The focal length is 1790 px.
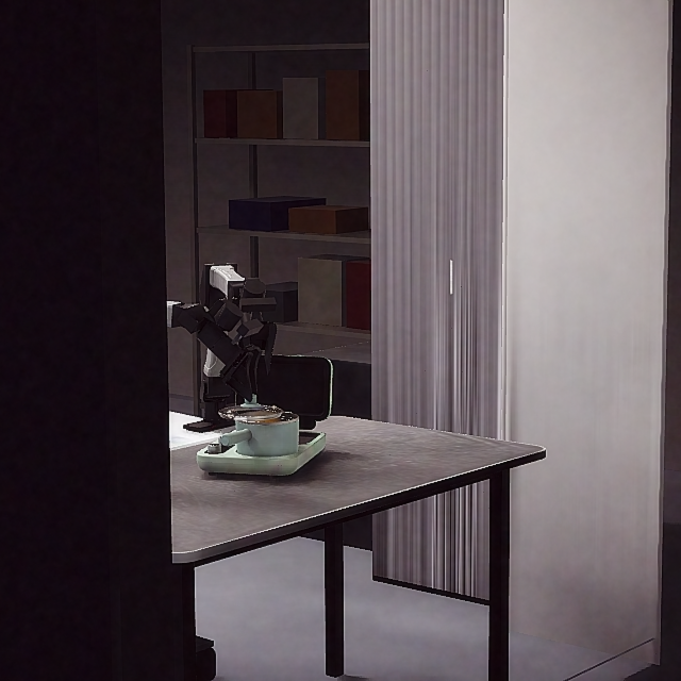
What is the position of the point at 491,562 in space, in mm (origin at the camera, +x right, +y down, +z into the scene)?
(404, 595, 4793)

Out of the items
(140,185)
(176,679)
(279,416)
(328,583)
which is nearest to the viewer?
(140,185)

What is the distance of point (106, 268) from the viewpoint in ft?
9.162

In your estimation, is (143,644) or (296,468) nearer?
(143,644)

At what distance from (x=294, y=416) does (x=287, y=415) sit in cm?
2.6

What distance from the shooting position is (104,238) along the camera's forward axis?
9.147 ft

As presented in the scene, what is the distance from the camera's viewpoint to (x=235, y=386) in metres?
4.357

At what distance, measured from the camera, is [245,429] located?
173.19 inches

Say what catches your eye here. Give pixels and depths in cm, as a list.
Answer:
- lid [262, 411]: 433.2 cm

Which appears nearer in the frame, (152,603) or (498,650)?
(152,603)

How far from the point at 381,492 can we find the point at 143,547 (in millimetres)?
1430

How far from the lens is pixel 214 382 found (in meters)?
4.977

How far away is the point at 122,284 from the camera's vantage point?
2806 millimetres

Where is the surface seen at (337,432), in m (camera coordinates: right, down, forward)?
(-0.007, 0.257, 4.983)

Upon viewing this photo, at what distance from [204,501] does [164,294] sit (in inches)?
54.00

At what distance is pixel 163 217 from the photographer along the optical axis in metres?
2.862

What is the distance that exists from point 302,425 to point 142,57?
2038mm

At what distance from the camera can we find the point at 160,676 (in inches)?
116.05
